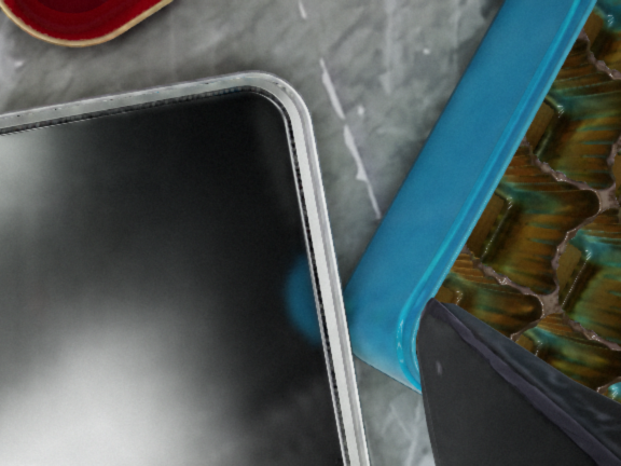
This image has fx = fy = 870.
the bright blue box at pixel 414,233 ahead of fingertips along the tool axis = 4.5 inches
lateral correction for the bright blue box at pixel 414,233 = right
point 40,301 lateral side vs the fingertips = left
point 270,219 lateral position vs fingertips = 1.1 inches right
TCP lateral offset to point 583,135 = 5.9 inches right
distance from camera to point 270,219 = 13.2 inches
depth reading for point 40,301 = 12.5 inches
